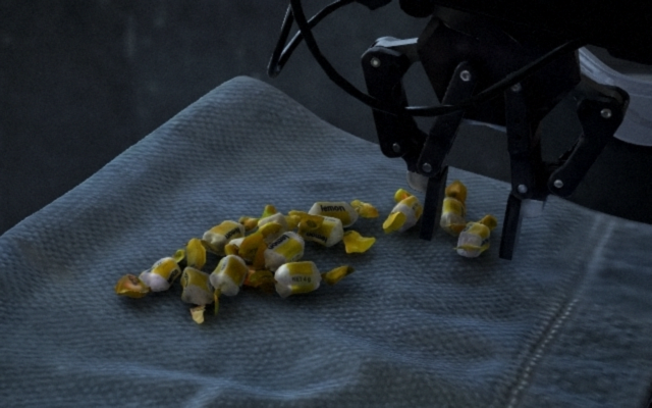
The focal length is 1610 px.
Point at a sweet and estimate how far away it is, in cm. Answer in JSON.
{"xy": [478, 237], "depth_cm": 87.1}
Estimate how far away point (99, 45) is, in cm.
110.2
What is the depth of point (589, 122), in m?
0.800
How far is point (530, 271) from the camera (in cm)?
87.2
